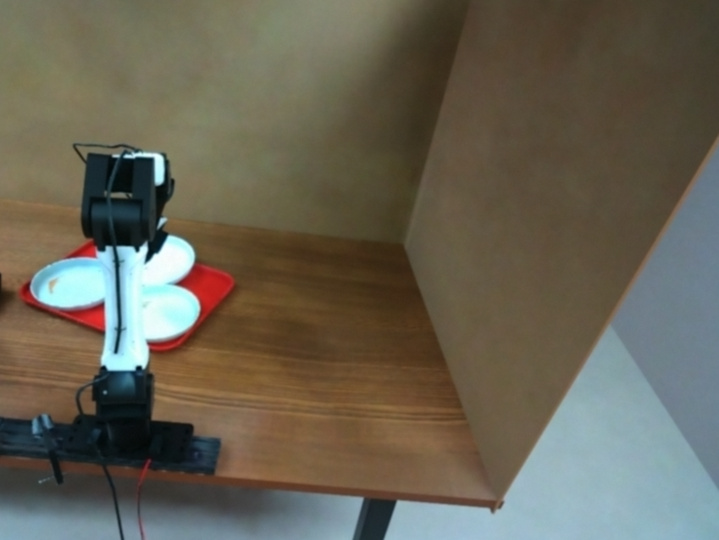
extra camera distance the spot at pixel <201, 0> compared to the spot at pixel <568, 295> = 42.3 cm
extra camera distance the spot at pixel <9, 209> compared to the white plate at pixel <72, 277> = 19.9 cm
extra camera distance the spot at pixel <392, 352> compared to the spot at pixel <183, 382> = 16.5 cm
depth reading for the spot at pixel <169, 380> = 103.3 cm
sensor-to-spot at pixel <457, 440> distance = 102.6 cm
